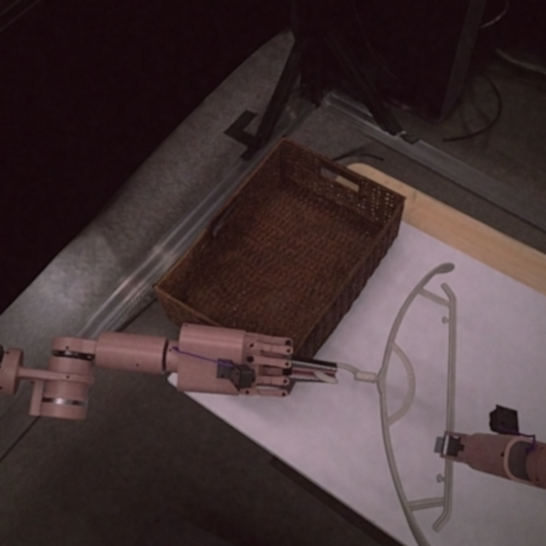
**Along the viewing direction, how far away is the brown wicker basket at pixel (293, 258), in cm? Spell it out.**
One hundred twenty centimetres

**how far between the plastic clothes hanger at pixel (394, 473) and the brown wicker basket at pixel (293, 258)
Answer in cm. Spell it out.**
Fifty-one centimetres

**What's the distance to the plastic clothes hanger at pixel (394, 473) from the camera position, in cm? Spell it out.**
Seventy-nine centimetres

